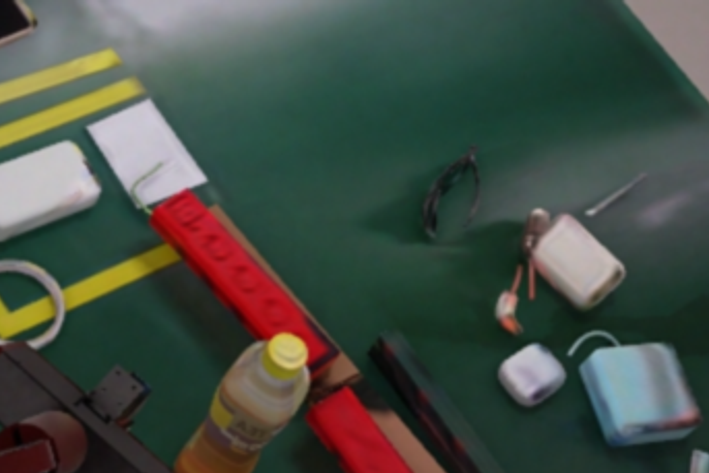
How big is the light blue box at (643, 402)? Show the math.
Physical size ≈ 9.4 cm
Endpoints: (623, 347), (658, 441)
Size in pixels = √((658 − 623)² + (441 − 347)²) = 100 px
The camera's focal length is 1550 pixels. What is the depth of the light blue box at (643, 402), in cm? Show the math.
Depth = focal length × physical size ÷ size in pixels = 1550 × 9.4 ÷ 100 = 145.7 cm
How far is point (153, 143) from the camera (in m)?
1.495
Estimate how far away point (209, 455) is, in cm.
127.9
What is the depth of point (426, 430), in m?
1.410
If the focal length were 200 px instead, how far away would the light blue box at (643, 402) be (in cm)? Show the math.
Depth = focal length × physical size ÷ size in pixels = 200 × 9.4 ÷ 100 = 18.8 cm
